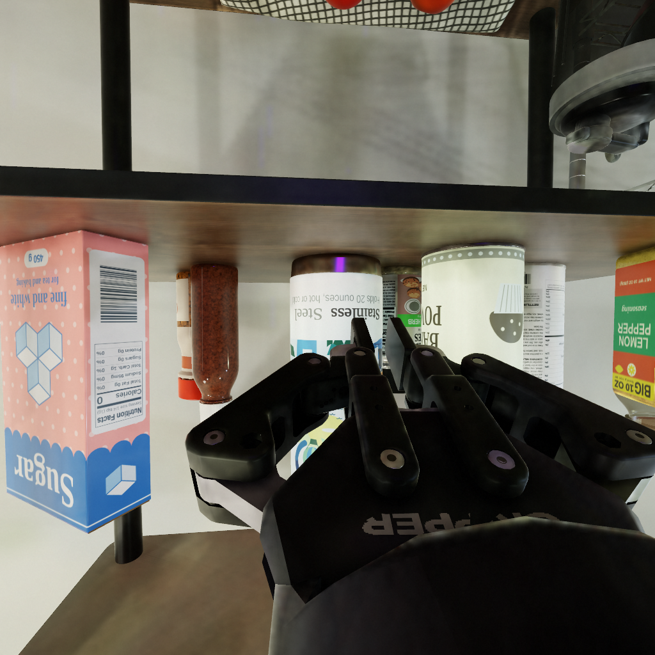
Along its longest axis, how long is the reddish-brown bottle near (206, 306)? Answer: 12.3 cm.
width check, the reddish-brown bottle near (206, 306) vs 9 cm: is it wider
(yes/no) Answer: No.
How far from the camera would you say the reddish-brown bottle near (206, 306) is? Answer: 27.0 cm.
